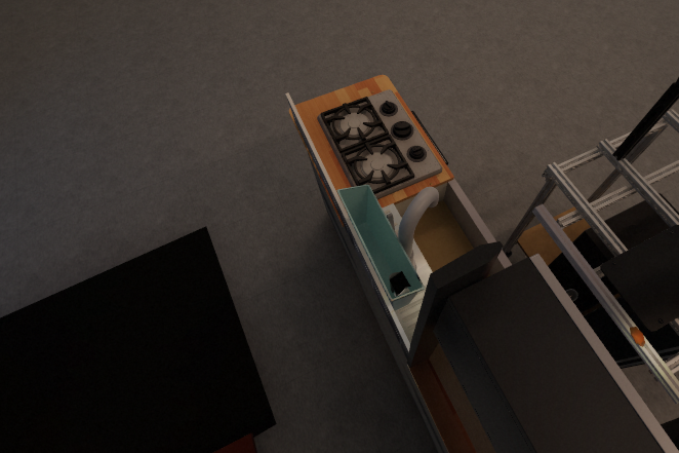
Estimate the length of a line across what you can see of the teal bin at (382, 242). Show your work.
Physical span: about 22.7 cm
Edges: (353, 187), (410, 301)
Span in pixels = sqrt((410 - 353)^2 + (301 - 187)^2) = 127 px
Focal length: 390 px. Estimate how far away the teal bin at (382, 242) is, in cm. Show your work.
Depth = focal length * physical span / span in pixels = 390 * 22.7 / 127 = 69.7 cm
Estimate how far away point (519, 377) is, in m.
0.264
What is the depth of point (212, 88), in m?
1.768
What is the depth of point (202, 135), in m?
1.642
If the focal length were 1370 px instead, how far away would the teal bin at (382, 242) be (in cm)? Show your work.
Depth = focal length * physical span / span in pixels = 1370 * 22.7 / 127 = 244.9 cm
